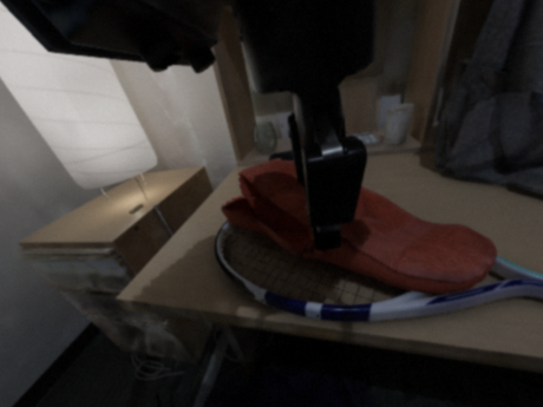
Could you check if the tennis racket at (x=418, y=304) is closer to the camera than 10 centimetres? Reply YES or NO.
NO
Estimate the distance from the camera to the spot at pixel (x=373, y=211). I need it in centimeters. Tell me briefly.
Looks like 33.3 centimetres.
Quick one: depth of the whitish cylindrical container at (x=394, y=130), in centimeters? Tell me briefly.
About 63.1 centimetres.
